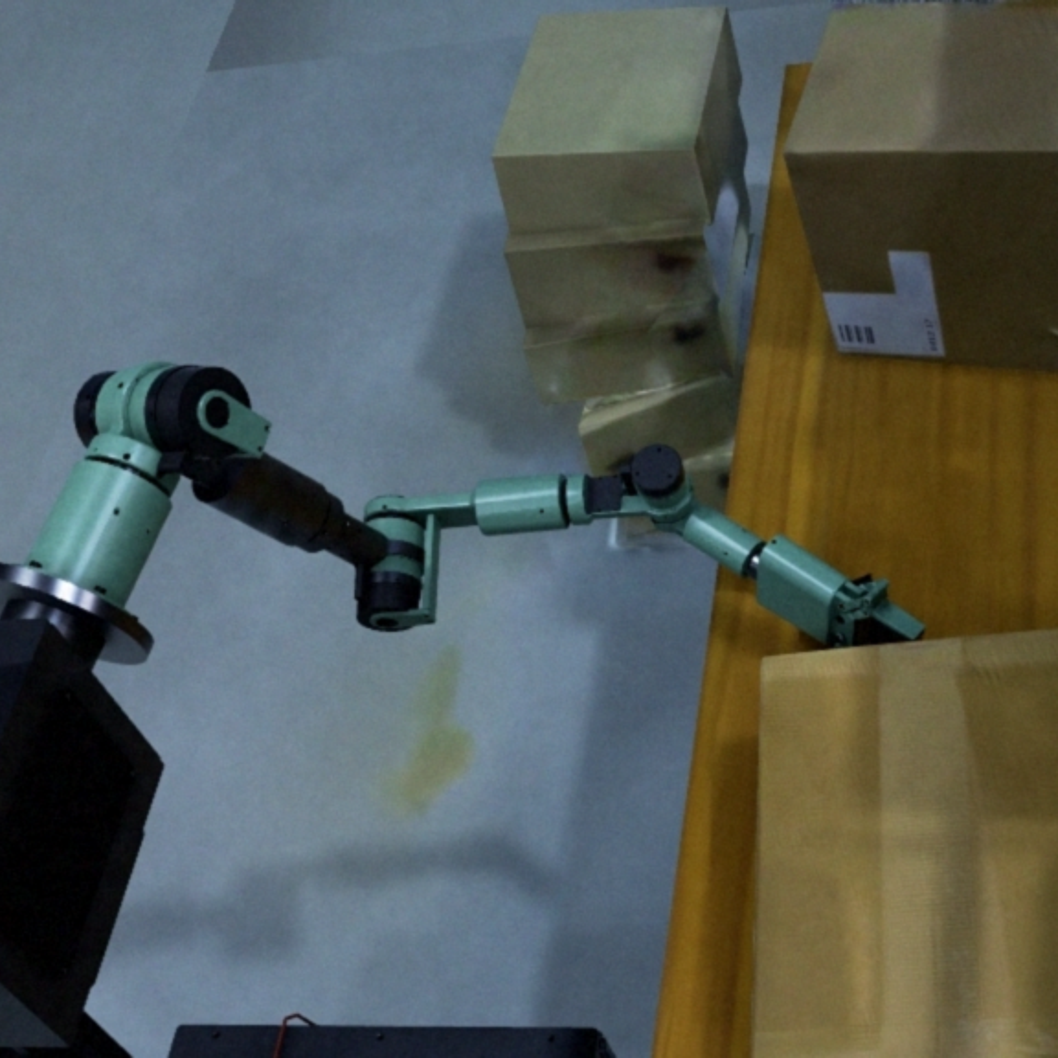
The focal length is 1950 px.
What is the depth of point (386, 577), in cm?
208.6
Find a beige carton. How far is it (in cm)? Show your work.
Position in the image: (658, 90)
Endpoints: (501, 125), (734, 114)
Apparent size = sqrt((734 - 501)^2 + (125 - 114)^2) = 233 px
Physical size: about 40.3 cm
Distance from the camera = focal length * physical size / apparent size = 1950 * 40.3 / 233 = 337.3 cm
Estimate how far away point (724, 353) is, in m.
3.26
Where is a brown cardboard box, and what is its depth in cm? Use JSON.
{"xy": [956, 248], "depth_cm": 224.5}
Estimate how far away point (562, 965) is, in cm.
291.2
